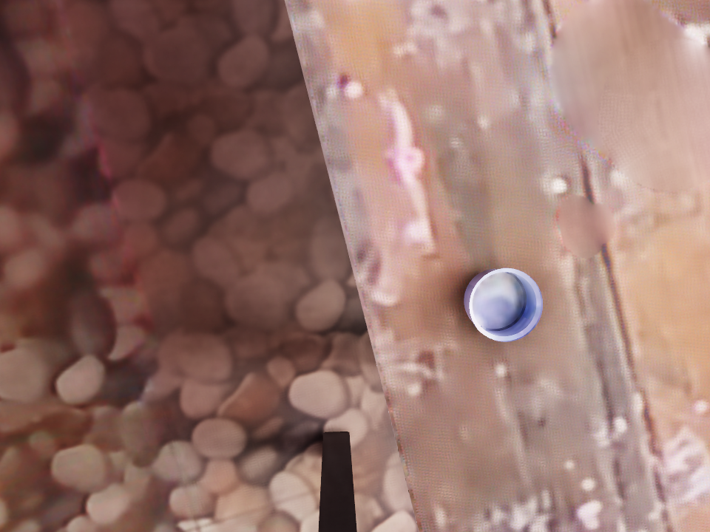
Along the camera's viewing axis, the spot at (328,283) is 101 cm out.
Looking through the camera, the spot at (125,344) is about 101 cm away.
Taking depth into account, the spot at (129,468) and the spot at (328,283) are 44 cm apart.
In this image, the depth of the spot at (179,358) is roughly 101 cm.
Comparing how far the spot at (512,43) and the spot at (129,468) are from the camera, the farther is the spot at (129,468).
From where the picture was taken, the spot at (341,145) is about 30 cm away.
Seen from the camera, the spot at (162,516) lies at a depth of 103 cm.
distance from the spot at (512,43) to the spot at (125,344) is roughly 87 cm
